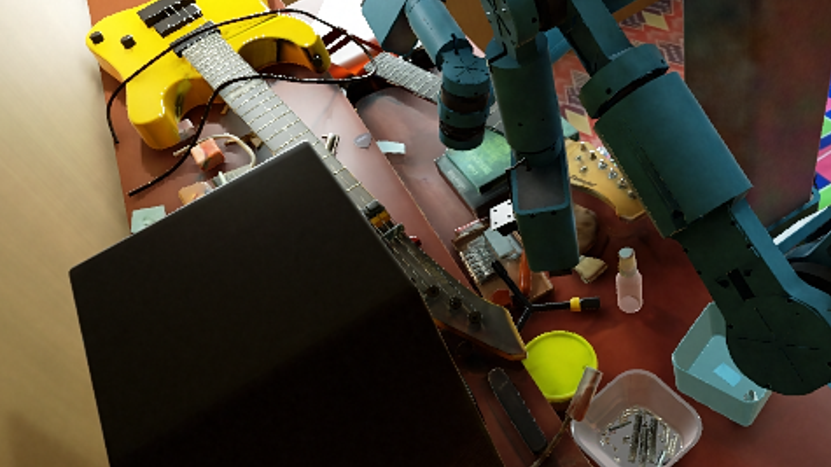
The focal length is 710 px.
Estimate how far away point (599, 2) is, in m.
0.48
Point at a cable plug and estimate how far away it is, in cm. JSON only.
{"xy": [586, 389], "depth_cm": 52.4}
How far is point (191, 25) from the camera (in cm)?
104.5
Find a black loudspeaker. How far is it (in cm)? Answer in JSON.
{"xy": [212, 411], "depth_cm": 33.2}
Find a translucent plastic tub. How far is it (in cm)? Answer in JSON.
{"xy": [637, 383], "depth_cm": 81.8}
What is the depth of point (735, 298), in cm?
47.6
